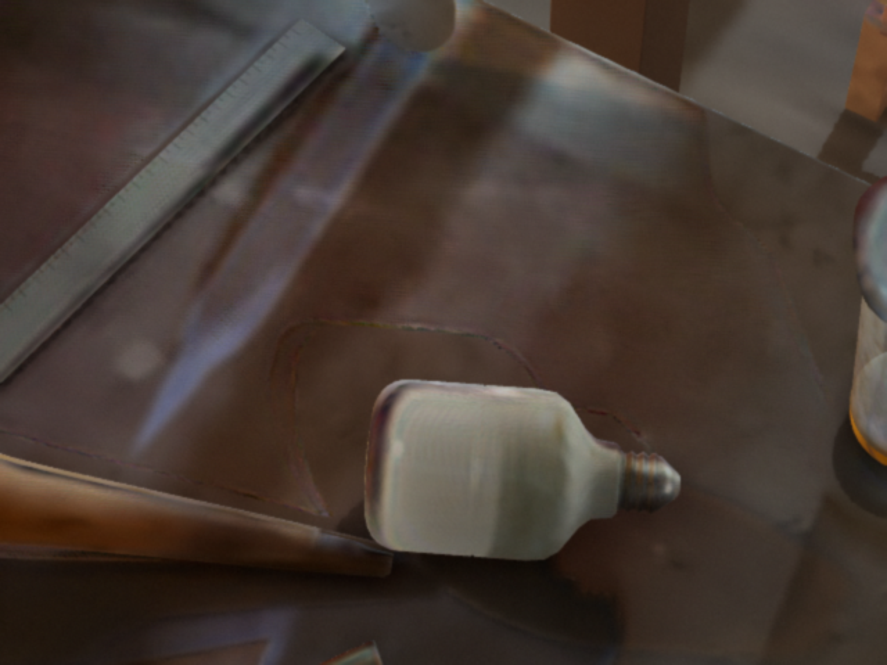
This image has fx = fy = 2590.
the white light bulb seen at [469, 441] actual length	135 mm
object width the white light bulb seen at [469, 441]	73 mm
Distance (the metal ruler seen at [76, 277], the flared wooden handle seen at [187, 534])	162 mm
